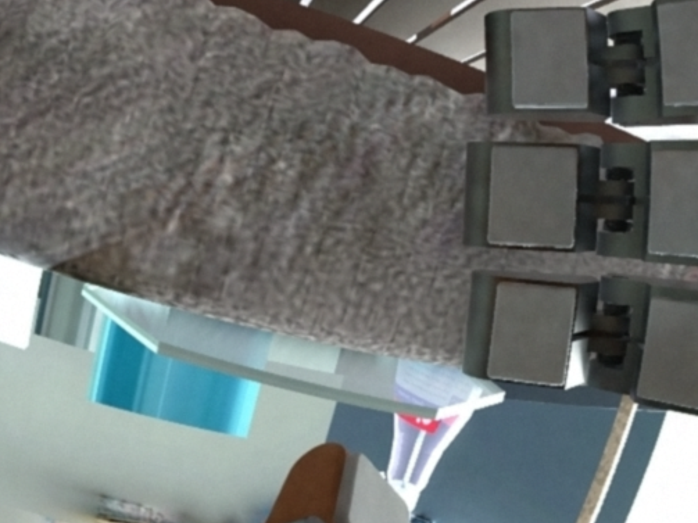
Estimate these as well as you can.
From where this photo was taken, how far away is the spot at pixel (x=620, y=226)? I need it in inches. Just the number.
5.6
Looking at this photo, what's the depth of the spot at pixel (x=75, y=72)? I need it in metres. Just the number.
0.149
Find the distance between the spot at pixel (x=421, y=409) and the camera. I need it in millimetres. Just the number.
148
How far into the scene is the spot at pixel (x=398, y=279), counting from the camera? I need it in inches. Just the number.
7.2
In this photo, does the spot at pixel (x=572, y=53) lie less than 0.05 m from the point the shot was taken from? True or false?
false
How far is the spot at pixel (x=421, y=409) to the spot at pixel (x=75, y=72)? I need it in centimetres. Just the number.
13.9
